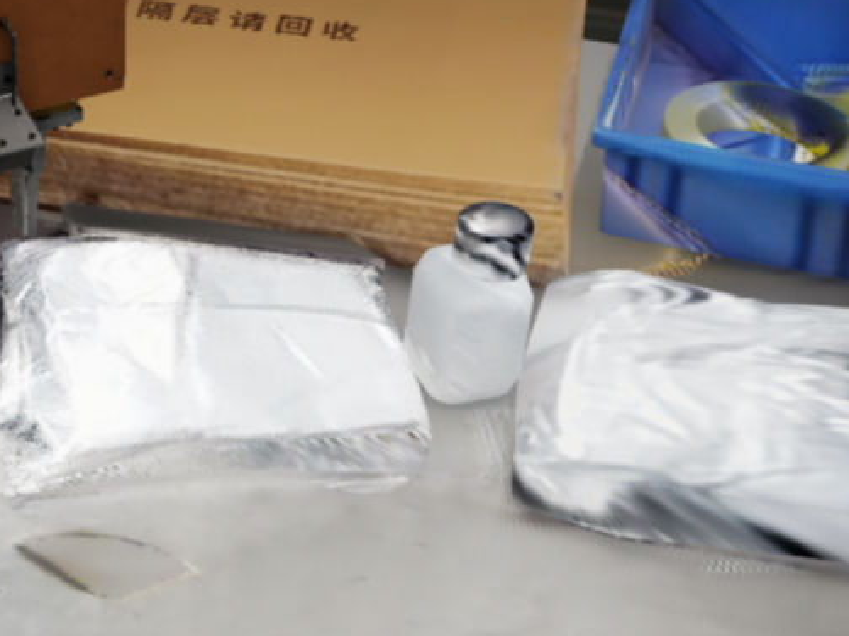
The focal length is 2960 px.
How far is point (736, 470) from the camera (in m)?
1.452
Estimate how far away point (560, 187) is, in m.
1.642
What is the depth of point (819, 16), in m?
1.837
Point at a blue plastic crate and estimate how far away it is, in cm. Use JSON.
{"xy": [682, 19], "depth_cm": 186.3}
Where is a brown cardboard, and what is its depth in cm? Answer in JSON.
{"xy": [366, 214], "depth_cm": 166.3}
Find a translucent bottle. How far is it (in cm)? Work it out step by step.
Position in the image: (451, 345)
Edges: (406, 316), (526, 337)
Size in the image = √((526 − 406)² + (337 − 316)²) = 122 px
True size ≈ 6.5 cm
Depth = focal length × true size / size in the image = 2960 × 6.5 / 122 = 157.7 cm
